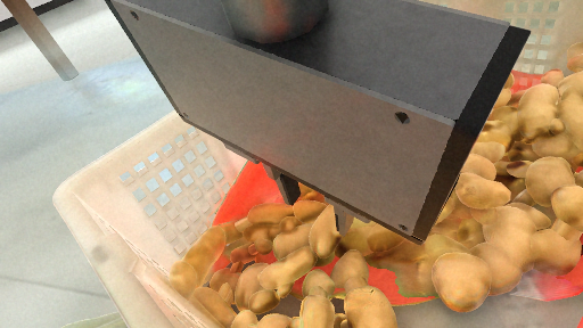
the spot at x=548, y=93 z distance from camera = 32.3 centimeters
spatial distance the spot at x=194, y=112 to the ginger root at pixel x=302, y=242 = 16.9 centimeters
the white plastic crate at pixel x=103, y=208 farther than the spot at x=387, y=75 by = 19.0 centimeters
depth difference (the ginger root at pixel x=302, y=242 farther than the spot at x=328, y=174) = 16.1 centimeters
camera depth of the spot at x=194, y=112 = 19.1 centimeters
larger camera distance the spot at x=424, y=276 or the spot at x=148, y=17 = the spot at x=424, y=276
the spot at x=385, y=140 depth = 10.9 centimeters
